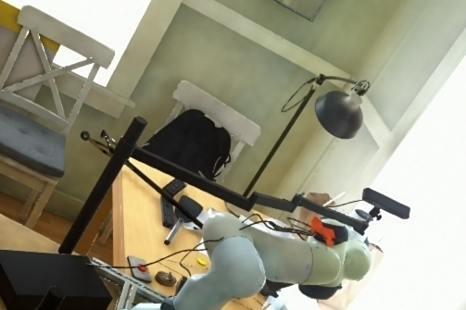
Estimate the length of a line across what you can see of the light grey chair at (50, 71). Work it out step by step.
Physical size: about 41.7 cm
Endpoints: (32, 112), (71, 25)
Apparent size = sqrt((71 - 32)^2 + (112 - 25)^2) = 95 px
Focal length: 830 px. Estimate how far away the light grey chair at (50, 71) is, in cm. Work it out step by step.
Distance = focal length * physical size / apparent size = 830 * 41.7 / 95 = 364.3 cm
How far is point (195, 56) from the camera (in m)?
3.753
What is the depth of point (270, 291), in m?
2.811
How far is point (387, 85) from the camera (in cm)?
355.9
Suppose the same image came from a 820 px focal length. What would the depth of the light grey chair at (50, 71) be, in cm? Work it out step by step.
Distance = focal length * physical size / apparent size = 820 * 41.7 / 95 = 359.9 cm
